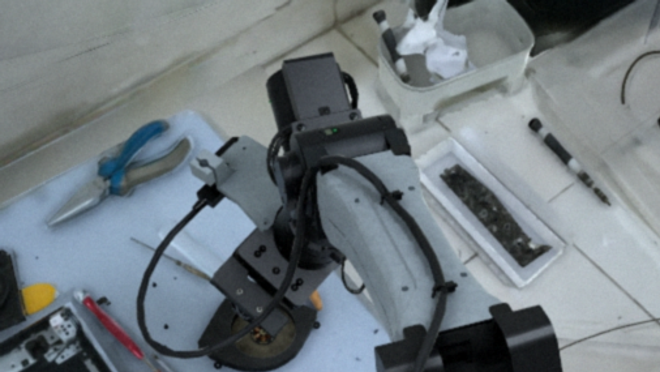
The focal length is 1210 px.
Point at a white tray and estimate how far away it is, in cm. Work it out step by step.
Location: (523, 218)
Endpoints: (427, 151), (544, 268)
Size in the image = sqrt((544 - 427)**2 + (268 - 151)**2) = 165 px
Real size ~ 21.9 cm
Distance = focal length * real size / size in the image = 1210 * 21.9 / 165 = 160.6 cm
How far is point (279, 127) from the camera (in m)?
0.876
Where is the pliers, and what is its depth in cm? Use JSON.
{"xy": [105, 184], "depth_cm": 120.1}
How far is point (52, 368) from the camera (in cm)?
106.9
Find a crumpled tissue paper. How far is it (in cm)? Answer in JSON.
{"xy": [454, 60], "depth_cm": 157.0}
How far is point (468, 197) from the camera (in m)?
1.550
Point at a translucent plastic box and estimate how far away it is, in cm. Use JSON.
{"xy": [588, 108], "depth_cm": 165.4}
